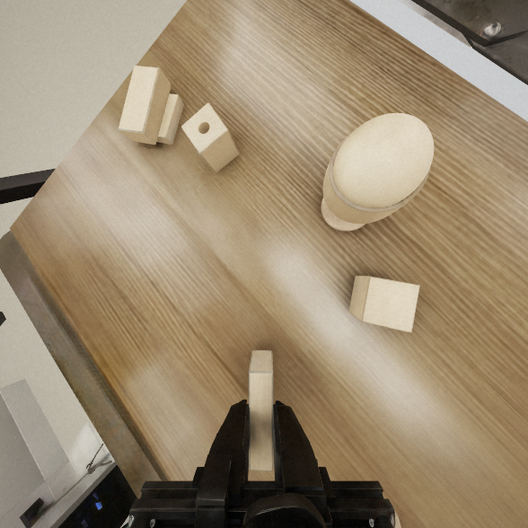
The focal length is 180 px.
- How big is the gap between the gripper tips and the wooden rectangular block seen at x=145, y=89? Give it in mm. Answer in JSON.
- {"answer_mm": 281}
